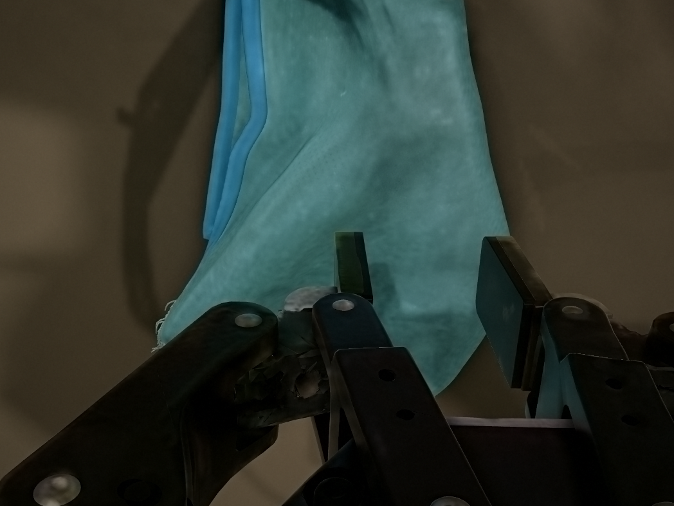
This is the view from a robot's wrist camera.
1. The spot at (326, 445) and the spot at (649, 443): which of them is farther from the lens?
the spot at (326, 445)
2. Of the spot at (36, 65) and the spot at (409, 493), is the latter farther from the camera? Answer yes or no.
no
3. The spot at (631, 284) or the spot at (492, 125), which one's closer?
the spot at (492, 125)
